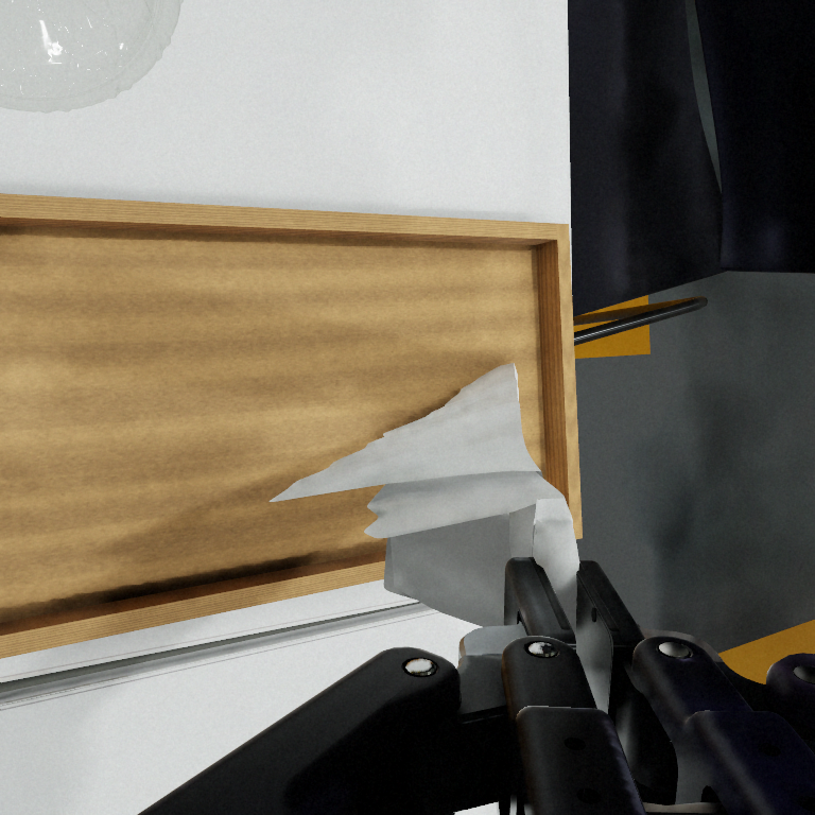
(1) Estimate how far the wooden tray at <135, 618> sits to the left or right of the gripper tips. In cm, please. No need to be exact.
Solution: left 13 cm
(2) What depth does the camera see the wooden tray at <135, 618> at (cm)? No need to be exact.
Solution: 30 cm
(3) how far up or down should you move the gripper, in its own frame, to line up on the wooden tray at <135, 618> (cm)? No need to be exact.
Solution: down 6 cm
